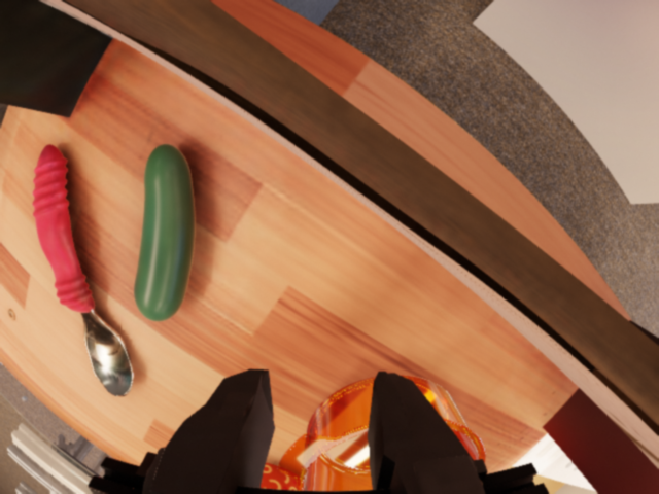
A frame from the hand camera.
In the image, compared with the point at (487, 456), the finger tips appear higher.
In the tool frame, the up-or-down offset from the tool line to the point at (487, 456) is 0.106 m down.
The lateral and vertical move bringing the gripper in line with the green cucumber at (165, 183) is 0.054 m left and 0.061 m up.
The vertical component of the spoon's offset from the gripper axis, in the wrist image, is 0.040 m up.
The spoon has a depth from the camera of 0.111 m.
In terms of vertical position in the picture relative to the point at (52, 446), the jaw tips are further up.
